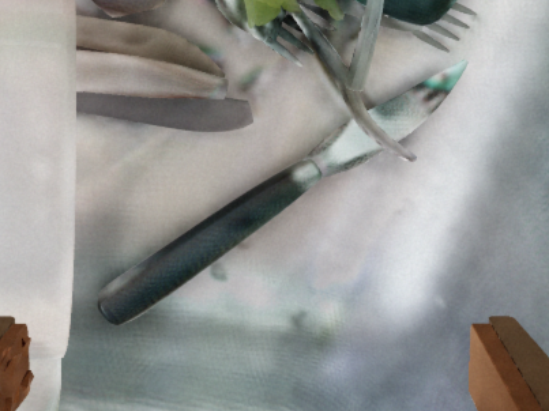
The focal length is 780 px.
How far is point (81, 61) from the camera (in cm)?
27.5
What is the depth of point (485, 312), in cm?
32.8
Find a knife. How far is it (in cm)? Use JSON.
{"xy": [180, 267], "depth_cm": 31.6}
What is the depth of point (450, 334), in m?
0.342
